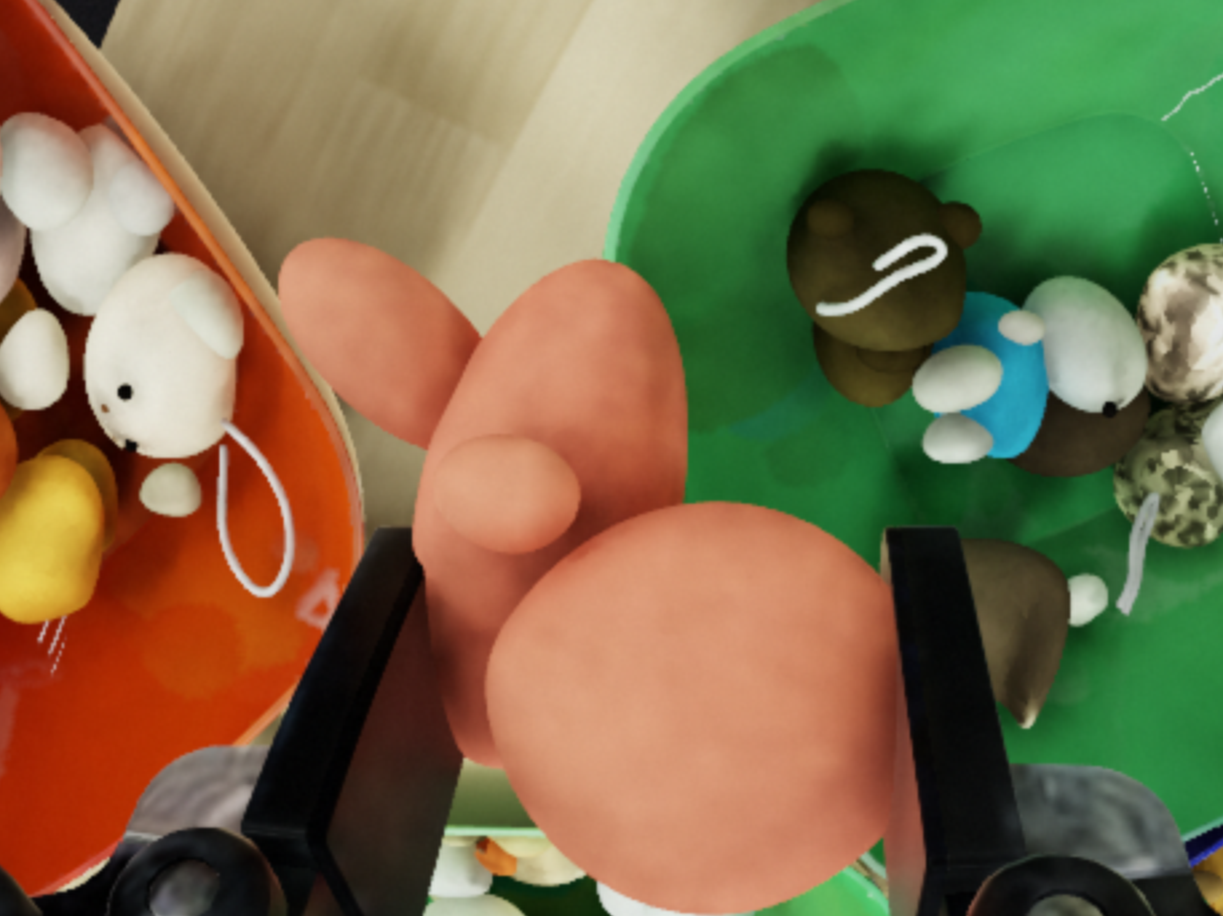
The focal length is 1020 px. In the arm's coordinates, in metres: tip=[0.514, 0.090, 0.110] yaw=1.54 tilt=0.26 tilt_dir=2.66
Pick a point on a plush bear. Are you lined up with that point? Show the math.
Plush bear: at (1061, 325)
Where the gripper would land: (656, 375)
Offset right in the image ≈ 0.092 m
Offset up in the image ≈ 0.000 m
Image right, in the arm's axes = (cos(yaw), sin(yaw)) = (cos(1.54), sin(1.54)) = (0.031, 1.000)
Image up, in the arm's axes = (-sin(yaw), cos(yaw)) = (-1.000, 0.031)
Move = offset right × image right + offset up × image up = 0.092 × (0.031, 1.000) + 0.000 × (-1.000, 0.031) = (0.003, 0.092) m
New position = tip + move = (0.514, 0.090) + (0.003, 0.092) = (0.517, 0.182) m
Distance to move = √(0.003² + 0.092²) = 0.092 m
Lined up (within 0.02 m)? 0.092 ≥ 0.02, so no
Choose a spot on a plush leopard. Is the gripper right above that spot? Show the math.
Plush leopard: at (1189, 448)
Where the gripper would land: (656, 375)
Offset right in the image ≈ 0.130 m
Offset up in the image ≈ -0.031 m
Image right, in the arm's axes = (cos(yaw), sin(yaw)) = (cos(1.54), sin(1.54)) = (0.031, 1.000)
Image up, in the arm's axes = (-sin(yaw), cos(yaw)) = (-1.000, 0.031)
Move = offset right × image right + offset up × image up = 0.130 × (0.031, 1.000) + (-0.031) × (-1.000, 0.031) = (0.035, 0.129) m
New position = tip + move = (0.514, 0.090) + (0.035, 0.129) = (0.549, 0.219) m
Distance to move = √(0.035² + 0.129²) = 0.134 m
Lined up (within 0.02 m)? 0.134 ≥ 0.02, so no
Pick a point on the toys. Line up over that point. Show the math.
Toys: at (143, 325)
Where the gripper would land: (656, 375)
Offset right in the image ≈ -0.108 m
Offset up in the image ≈ 0.010 m
Image right, in the arm's axes = (cos(yaw), sin(yaw)) = (cos(1.54), sin(1.54)) = (0.031, 1.000)
Image up, in the arm's axes = (-sin(yaw), cos(yaw)) = (-1.000, 0.031)
Move = offset right × image right + offset up × image up = -0.108 × (0.031, 1.000) + 0.010 × (-1.000, 0.031) = (-0.013, -0.108) m
New position = tip + move = (0.514, 0.090) + (-0.013, -0.108) = (0.501, -0.018) m
Distance to move = √((-0.013)² + (-0.108)²) = 0.109 m
Lined up to begin with (within 0.02 m)? 0.109 ≥ 0.02, so no
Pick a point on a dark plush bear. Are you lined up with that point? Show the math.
Dark plush bear: at (873, 282)
Where the gripper would land: (656, 375)
Offset right in the image ≈ 0.044 m
Offset up in the image ≈ 0.012 m
Image right, in the arm's axes = (cos(yaw), sin(yaw)) = (cos(1.54), sin(1.54)) = (0.031, 1.000)
Image up, in the arm's axes = (-sin(yaw), cos(yaw)) = (-1.000, 0.031)
Move = offset right × image right + offset up × image up = 0.044 × (0.031, 1.000) + 0.012 × (-1.000, 0.031) = (-0.011, 0.044) m
New position = tip + move = (0.514, 0.090) + (-0.011, 0.044) = (0.503, 0.134) m
Distance to move = √((-0.011)² + 0.044²) = 0.045 m
Lined up (within 0.02 m)? 0.045 ≥ 0.02, so no
